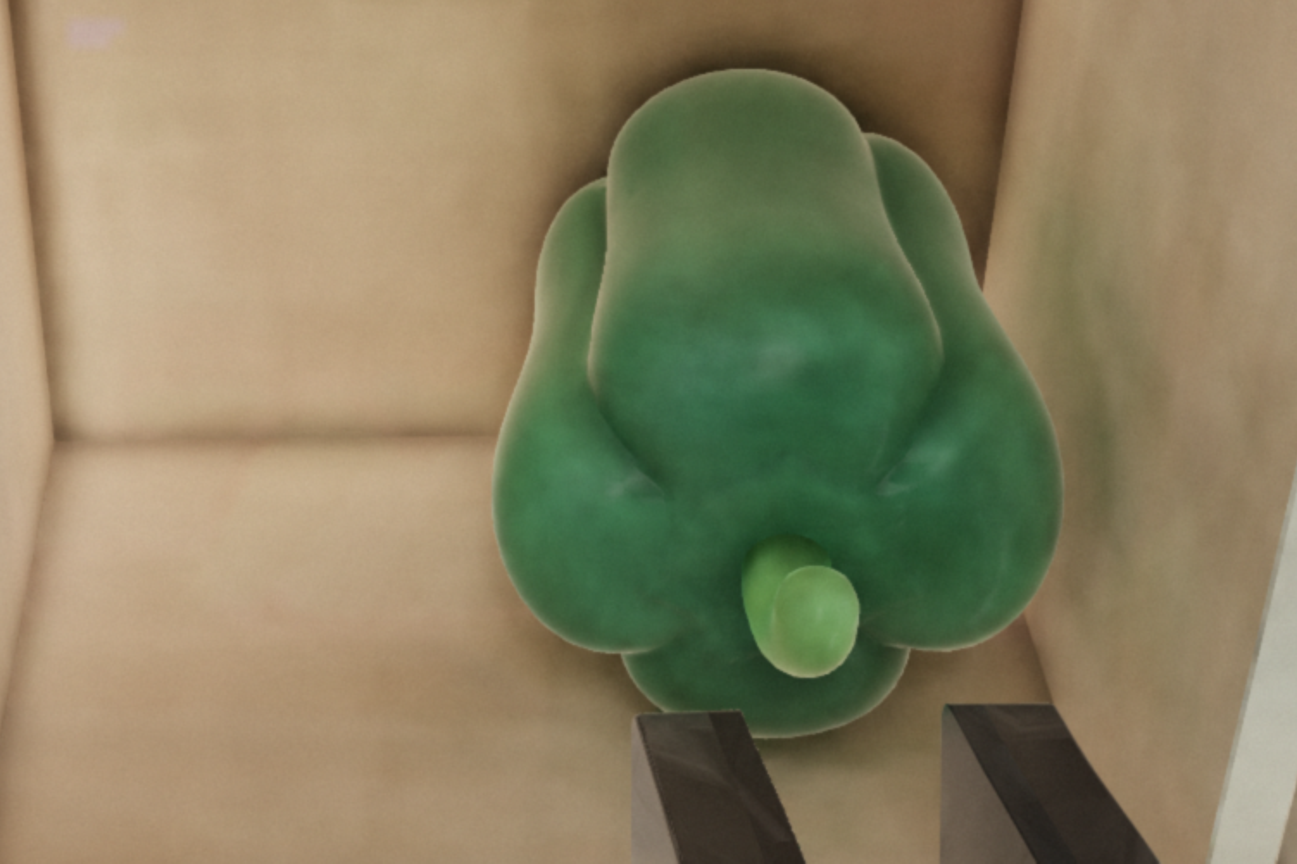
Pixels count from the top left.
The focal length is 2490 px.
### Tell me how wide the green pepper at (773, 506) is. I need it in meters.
0.048

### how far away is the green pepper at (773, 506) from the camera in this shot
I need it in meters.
0.212

